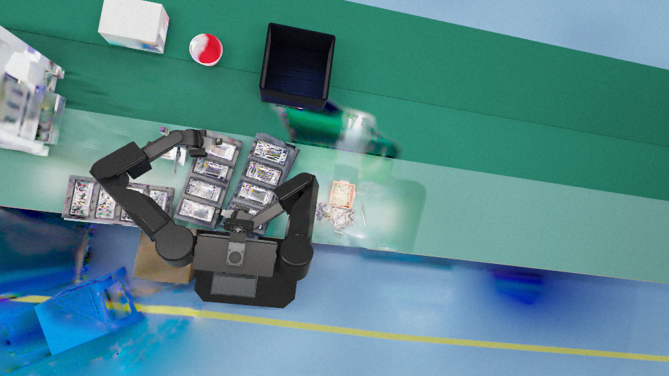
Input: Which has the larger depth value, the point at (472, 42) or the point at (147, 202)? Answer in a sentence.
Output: The point at (472, 42), it's more distant.
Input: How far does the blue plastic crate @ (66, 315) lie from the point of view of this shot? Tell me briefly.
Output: Looks like 2.0 metres.
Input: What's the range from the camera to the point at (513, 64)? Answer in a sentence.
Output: It's roughly 2.2 metres from the lens.
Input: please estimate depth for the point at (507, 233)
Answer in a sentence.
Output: I'd say 2.1 metres.
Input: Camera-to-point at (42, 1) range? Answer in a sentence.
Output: It's roughly 1.8 metres from the lens.
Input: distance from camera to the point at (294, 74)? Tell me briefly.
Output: Close to 2.0 metres.
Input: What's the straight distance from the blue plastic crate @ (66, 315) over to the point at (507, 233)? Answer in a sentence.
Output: I get 2.4 metres.
